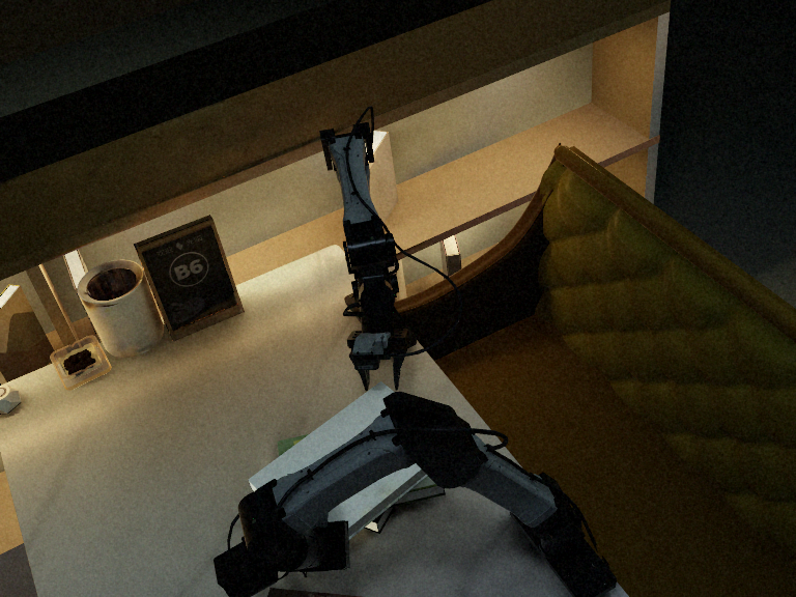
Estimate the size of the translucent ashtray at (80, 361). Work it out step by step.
True span ≈ 9.9 cm
Edges: (57, 374), (103, 350)
Apparent span = sqrt((103 - 57)^2 + (374 - 350)^2) = 52 px
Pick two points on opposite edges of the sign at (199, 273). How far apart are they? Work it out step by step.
True span ≈ 16.1 cm
Edges: (152, 293), (227, 263)
Apparent span = sqrt((227 - 152)^2 + (293 - 263)^2) = 81 px
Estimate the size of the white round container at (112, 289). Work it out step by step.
True span ≈ 20.0 cm
Edges: (101, 264), (146, 352)
Apparent span = sqrt((146 - 101)^2 + (352 - 264)^2) = 99 px
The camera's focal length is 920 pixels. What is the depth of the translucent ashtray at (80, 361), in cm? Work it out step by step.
Distance from the camera = focal length * true span / apparent span = 920 * 9.9 / 52 = 175.2 cm
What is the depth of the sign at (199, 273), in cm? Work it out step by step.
Distance from the camera = focal length * true span / apparent span = 920 * 16.1 / 81 = 182.9 cm
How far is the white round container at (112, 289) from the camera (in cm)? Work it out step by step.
Distance from the camera = focal length * true span / apparent span = 920 * 20.0 / 99 = 185.9 cm
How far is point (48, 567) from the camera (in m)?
1.549
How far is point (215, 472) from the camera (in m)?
1.657
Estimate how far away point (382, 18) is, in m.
1.964
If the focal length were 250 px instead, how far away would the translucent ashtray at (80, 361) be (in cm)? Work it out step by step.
Distance from the camera = focal length * true span / apparent span = 250 * 9.9 / 52 = 47.6 cm
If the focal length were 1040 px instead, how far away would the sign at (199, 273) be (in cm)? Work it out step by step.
Distance from the camera = focal length * true span / apparent span = 1040 * 16.1 / 81 = 206.7 cm
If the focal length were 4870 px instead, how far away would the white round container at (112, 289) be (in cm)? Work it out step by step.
Distance from the camera = focal length * true span / apparent span = 4870 * 20.0 / 99 = 983.8 cm
